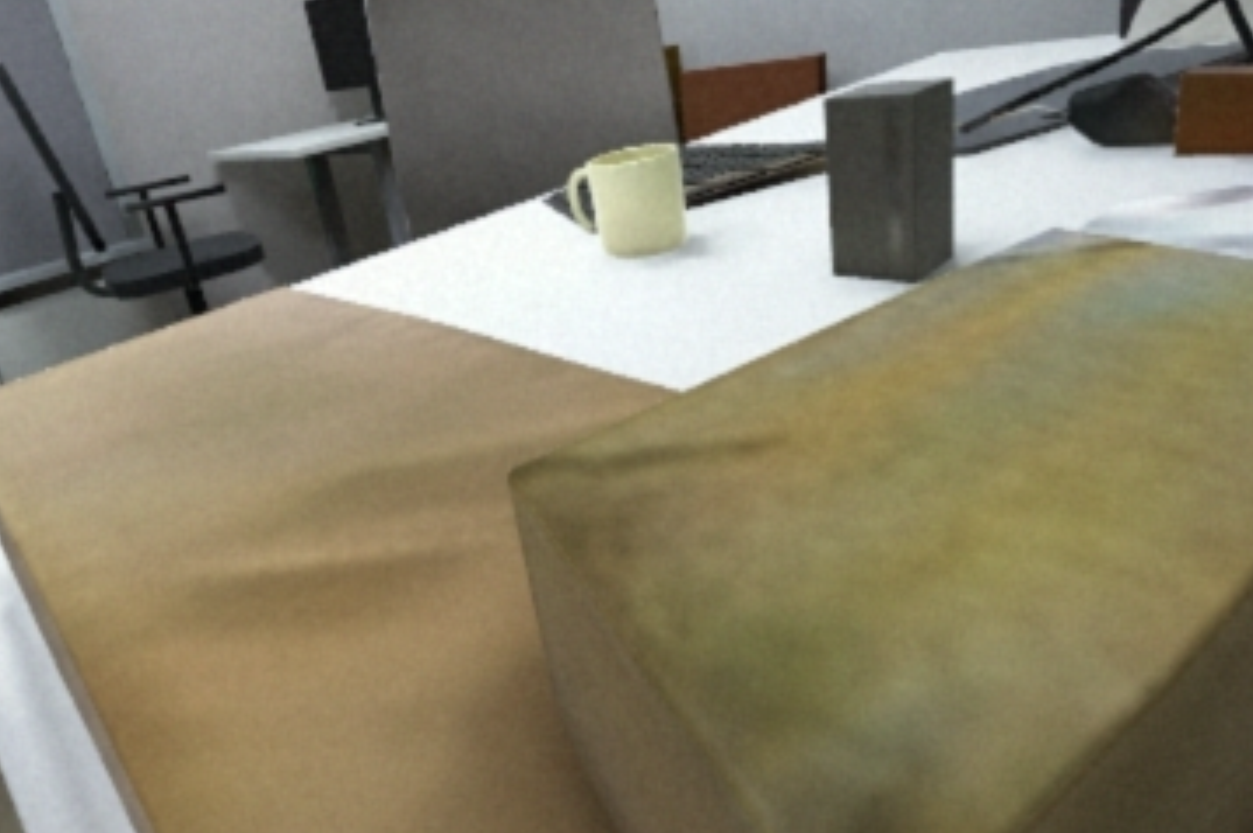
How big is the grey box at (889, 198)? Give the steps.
Physical size ≈ 12.4 cm
Opposite edges: (889, 81), (889, 279)
Apparent size = 279 − 81 = 198 px
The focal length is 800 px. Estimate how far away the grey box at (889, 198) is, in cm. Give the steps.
Distance from the camera = focal length × physical size ÷ apparent size = 800 × 12.4 ÷ 198 = 50.1 cm
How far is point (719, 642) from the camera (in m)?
0.081
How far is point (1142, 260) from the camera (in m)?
0.161
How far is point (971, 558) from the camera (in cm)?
8.7
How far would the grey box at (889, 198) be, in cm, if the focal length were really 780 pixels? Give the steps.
Distance from the camera = focal length × physical size ÷ apparent size = 780 × 12.4 ÷ 198 = 48.8 cm
